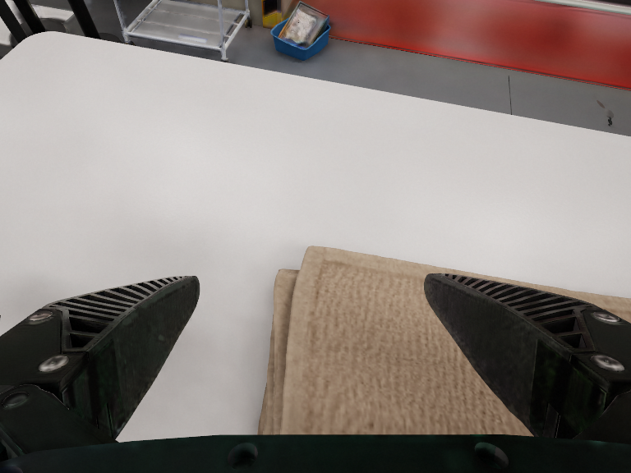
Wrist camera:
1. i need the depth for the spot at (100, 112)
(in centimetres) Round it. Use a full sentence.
In camera coordinates, the spot at (100, 112) has a depth of 43 centimetres.
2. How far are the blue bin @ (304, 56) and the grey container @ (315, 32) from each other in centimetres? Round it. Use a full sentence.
The blue bin @ (304, 56) and the grey container @ (315, 32) are 15 centimetres apart.
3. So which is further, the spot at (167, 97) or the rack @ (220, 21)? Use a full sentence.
Of the spot at (167, 97) and the rack @ (220, 21), the more remote from the camera is the rack @ (220, 21).
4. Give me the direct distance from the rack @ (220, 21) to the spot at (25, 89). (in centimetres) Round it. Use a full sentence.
A string stretched from the rack @ (220, 21) to the spot at (25, 89) would measure 141 centimetres.
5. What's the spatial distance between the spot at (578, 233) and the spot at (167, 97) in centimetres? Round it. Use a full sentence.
The real-world distance between the spot at (578, 233) and the spot at (167, 97) is approximately 51 centimetres.
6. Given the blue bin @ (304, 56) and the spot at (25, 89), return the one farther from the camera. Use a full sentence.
Checking the blue bin @ (304, 56) against the spot at (25, 89), the farther from the camera turns out to be the blue bin @ (304, 56).
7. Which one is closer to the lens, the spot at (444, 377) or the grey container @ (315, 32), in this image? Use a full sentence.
Checking the spot at (444, 377) against the grey container @ (315, 32), the one with less depth is the spot at (444, 377).
